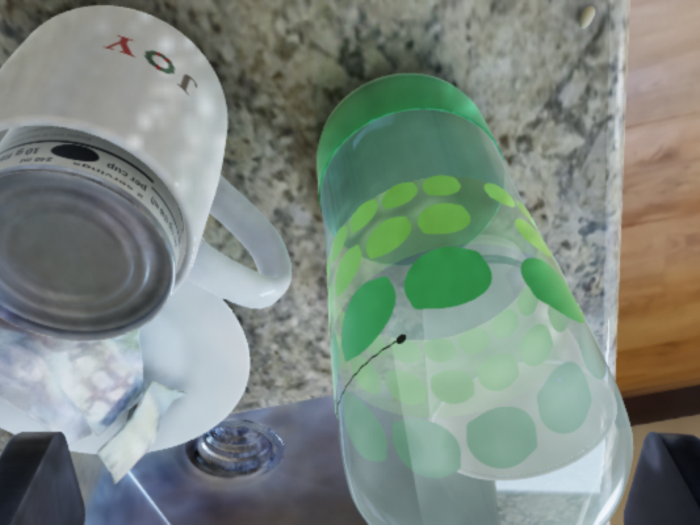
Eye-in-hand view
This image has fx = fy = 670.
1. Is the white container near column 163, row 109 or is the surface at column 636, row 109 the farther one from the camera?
the surface at column 636, row 109
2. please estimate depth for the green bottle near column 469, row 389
16.4 cm
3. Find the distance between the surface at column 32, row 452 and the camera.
9.3 cm
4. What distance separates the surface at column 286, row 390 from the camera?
45.2 cm
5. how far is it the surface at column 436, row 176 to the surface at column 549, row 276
5.5 cm
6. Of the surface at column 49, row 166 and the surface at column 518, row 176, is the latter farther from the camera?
yes
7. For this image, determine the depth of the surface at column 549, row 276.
20.3 cm
